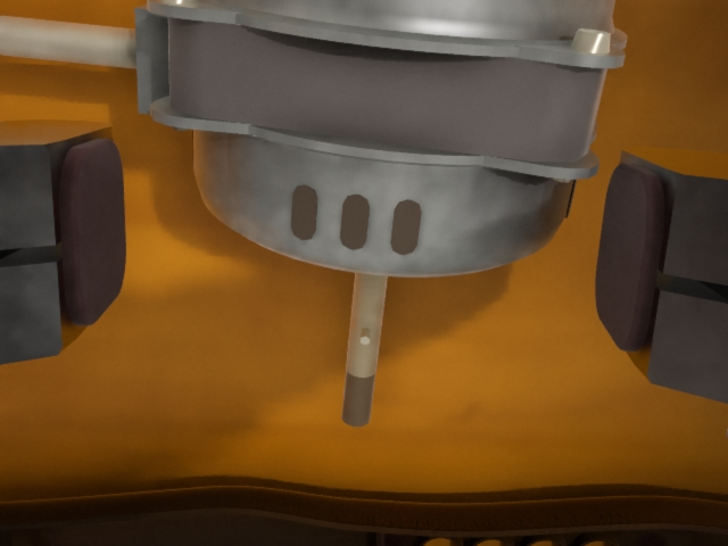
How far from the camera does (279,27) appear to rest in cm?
11.4

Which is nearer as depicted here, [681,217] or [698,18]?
[681,217]

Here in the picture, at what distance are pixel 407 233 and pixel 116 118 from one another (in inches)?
4.40

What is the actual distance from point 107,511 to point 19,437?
4.2cm

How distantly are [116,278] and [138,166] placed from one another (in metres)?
0.076

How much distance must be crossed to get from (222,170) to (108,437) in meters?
0.147

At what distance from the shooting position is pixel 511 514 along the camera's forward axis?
233 millimetres

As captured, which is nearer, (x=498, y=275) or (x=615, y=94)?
(x=615, y=94)

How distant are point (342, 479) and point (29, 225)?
0.168m

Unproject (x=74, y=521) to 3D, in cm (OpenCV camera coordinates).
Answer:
(-9.1, 7.8, 23.5)

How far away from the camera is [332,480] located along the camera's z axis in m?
0.254

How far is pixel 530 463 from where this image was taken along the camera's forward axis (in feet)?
0.812

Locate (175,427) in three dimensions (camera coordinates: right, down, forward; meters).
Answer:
(-0.062, 0.051, 0.246)

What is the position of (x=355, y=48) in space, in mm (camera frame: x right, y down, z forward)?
(-1, -35, 117)

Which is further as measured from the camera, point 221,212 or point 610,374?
point 610,374

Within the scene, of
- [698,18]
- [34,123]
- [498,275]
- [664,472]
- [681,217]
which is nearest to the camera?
[681,217]

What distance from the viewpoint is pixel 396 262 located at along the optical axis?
13.0cm

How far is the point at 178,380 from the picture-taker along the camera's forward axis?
0.782 feet

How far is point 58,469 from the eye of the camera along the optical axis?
0.256 m

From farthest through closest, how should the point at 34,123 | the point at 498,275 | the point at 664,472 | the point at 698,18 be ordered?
the point at 664,472 > the point at 498,275 > the point at 698,18 > the point at 34,123

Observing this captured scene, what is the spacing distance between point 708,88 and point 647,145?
0.020 meters

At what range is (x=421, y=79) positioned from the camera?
11.8 cm

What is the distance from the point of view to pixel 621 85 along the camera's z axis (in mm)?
194
